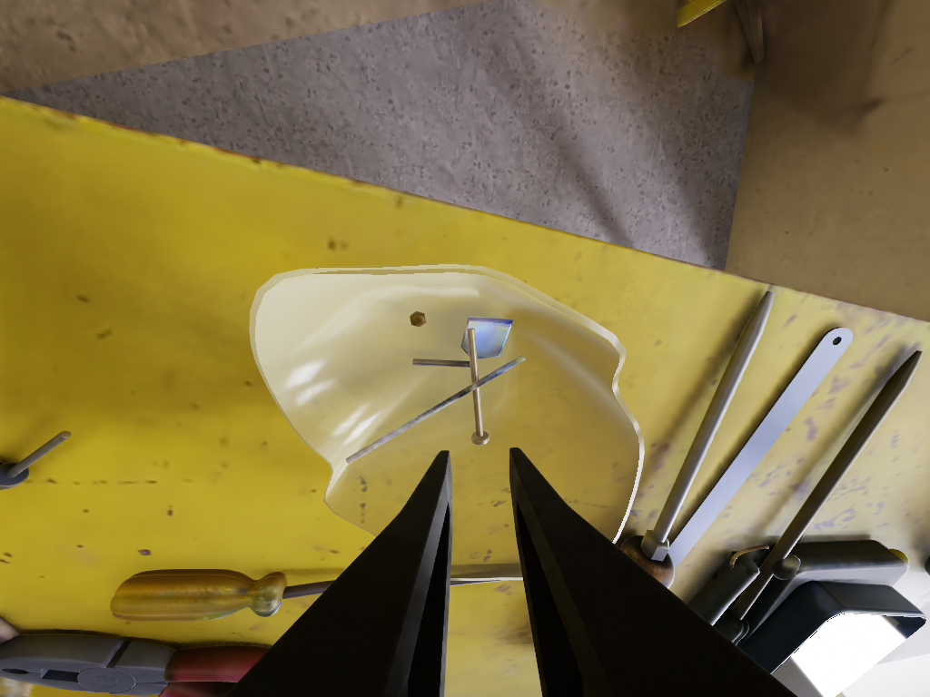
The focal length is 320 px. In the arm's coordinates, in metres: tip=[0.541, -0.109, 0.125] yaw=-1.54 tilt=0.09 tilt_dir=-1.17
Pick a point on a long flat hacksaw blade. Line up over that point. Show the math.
Long flat hacksaw blade: at (726, 485)
Spot straight below the gripper: (470, 411)
Error right in the picture ~ 0.130 m
Error up in the picture ~ -0.063 m
Picture right, in the arm's axes = (cos(yaw), sin(yaw)) = (cos(-1.54), sin(-1.54)) = (0.031, -1.000)
Picture up, in the arm's axes = (-sin(yaw), cos(yaw)) = (1.000, 0.031)
Move = error right * picture right + error up * picture up = 0.130 * (0.031, -1.000) + (-0.063) * (1.000, 0.031) = (-0.059, -0.132) m
New position = tip + move = (0.541, -0.109) + (-0.059, -0.132) = (0.482, -0.241) m
Distance to move = sqrt((-0.059)**2 + (-0.132)**2) = 0.145 m
Lined up to begin with (within 0.02 m)? 0.145 >= 0.02, so no
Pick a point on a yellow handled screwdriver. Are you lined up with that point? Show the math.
Yellow handled screwdriver: at (207, 595)
Spot straight below the gripper: (470, 411)
Error right in the picture ~ -0.126 m
Error up in the picture ~ -0.080 m
Picture right, in the arm's axes = (cos(yaw), sin(yaw)) = (cos(-1.54), sin(-1.54)) = (0.031, -1.000)
Picture up, in the arm's axes = (-sin(yaw), cos(yaw)) = (1.000, 0.031)
Move = error right * picture right + error up * picture up = -0.126 * (0.031, -1.000) + (-0.080) * (1.000, 0.031) = (-0.084, 0.124) m
New position = tip + move = (0.541, -0.109) + (-0.084, 0.124) = (0.457, 0.015) m
Distance to move = sqrt((-0.084)**2 + 0.124**2) = 0.150 m
Lined up (within 0.02 m)? 0.150 >= 0.02, so no
